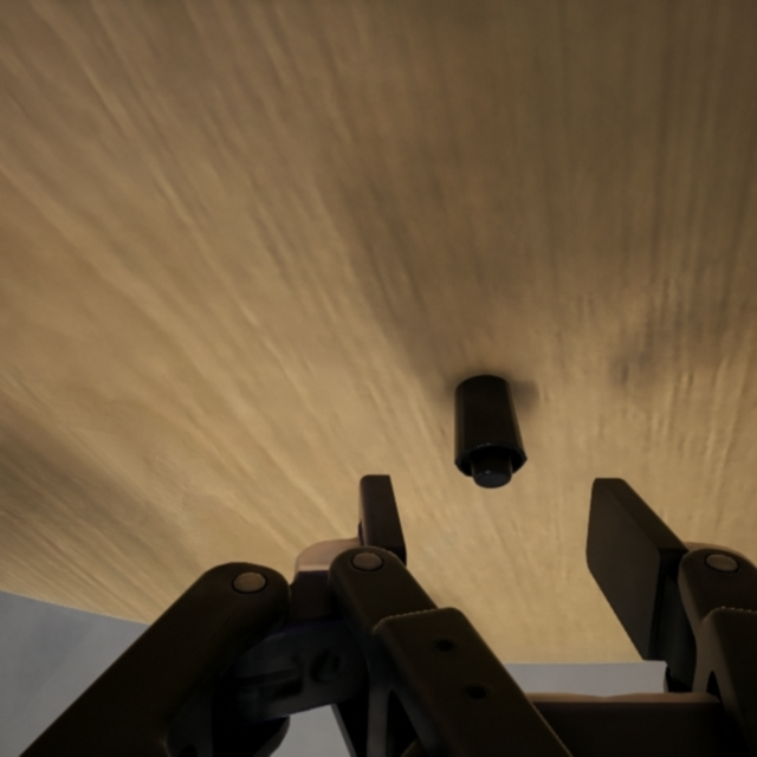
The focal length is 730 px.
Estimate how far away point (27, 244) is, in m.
0.160
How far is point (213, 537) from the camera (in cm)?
27.6
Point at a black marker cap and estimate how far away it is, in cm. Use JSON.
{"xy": [478, 441], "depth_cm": 18.4}
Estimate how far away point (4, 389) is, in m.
0.202
